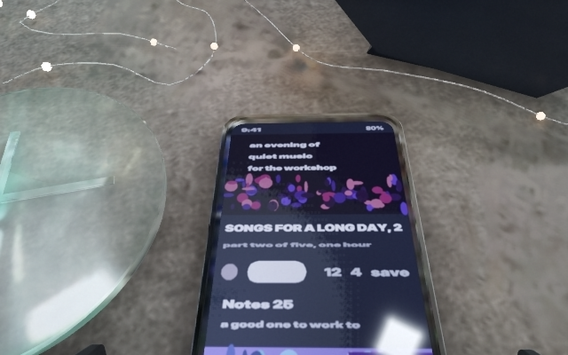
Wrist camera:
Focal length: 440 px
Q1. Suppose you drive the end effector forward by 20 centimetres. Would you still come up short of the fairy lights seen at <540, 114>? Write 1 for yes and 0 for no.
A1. 0

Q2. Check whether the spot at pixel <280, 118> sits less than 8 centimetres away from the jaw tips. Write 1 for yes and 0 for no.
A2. 0

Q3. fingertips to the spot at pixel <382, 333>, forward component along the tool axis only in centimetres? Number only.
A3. 1.9

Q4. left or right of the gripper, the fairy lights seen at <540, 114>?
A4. right

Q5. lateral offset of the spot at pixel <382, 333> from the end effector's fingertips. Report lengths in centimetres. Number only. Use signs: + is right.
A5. 2.2

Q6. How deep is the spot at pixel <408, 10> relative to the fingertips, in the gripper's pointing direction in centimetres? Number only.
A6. 12.0

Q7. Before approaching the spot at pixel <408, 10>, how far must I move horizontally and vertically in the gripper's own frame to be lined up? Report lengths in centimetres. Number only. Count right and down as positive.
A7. (4.3, -7.7)

